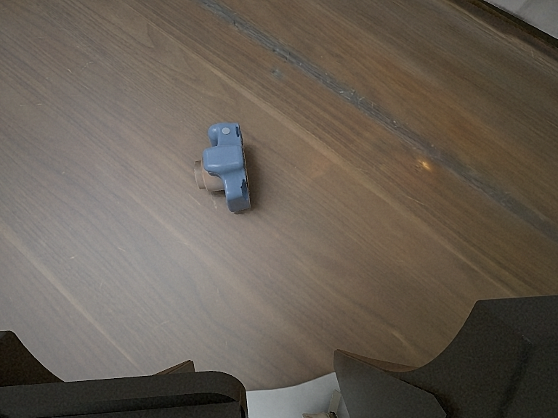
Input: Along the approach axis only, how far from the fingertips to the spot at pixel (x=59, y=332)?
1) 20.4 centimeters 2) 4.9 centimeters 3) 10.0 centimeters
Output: 3)
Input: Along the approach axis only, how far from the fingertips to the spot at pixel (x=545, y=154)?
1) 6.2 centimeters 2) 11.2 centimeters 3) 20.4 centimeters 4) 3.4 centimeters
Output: 3)
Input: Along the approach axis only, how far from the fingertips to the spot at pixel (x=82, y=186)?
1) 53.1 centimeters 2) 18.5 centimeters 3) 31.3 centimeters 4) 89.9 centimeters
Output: 2)
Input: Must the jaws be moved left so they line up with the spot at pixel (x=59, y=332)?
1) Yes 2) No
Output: 1)
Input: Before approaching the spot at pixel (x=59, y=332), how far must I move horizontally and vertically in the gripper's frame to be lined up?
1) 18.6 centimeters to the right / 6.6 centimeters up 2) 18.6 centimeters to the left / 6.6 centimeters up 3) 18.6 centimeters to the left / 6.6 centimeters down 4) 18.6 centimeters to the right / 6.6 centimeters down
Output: 3)
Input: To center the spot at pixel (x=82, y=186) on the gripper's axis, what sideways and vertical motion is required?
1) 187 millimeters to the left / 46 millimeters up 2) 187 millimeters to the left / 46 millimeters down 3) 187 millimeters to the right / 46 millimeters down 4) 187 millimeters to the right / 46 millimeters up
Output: 1)
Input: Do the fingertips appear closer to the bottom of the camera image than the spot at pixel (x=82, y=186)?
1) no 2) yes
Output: 2)
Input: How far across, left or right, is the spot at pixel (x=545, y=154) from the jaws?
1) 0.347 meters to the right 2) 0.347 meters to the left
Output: 1)
